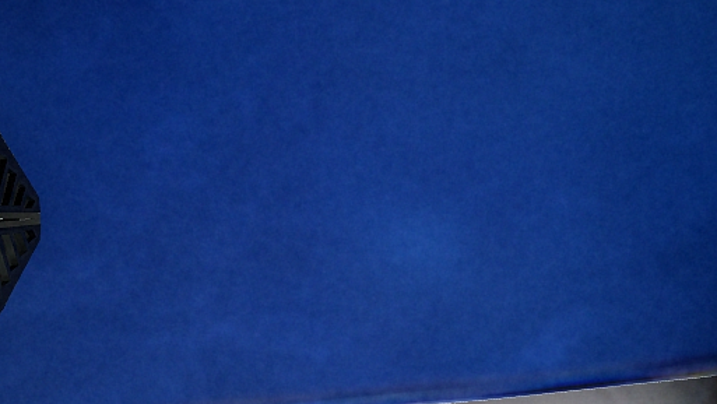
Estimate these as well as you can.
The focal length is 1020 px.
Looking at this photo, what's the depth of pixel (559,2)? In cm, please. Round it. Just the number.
28
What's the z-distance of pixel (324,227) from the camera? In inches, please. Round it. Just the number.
10
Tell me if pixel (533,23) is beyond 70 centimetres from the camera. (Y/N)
N
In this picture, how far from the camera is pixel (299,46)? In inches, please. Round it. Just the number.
10
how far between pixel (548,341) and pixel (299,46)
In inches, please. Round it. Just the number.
4
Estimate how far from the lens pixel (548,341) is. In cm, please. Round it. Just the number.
28
